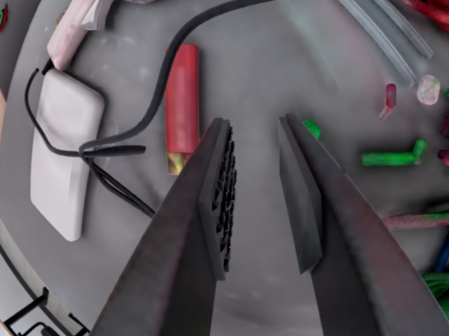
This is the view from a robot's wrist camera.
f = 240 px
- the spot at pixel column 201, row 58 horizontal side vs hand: left
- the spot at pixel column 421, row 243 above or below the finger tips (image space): below
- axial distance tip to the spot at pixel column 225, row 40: 3 inches
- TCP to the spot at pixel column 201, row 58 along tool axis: 3 inches
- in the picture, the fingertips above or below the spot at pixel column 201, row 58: below
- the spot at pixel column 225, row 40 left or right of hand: left
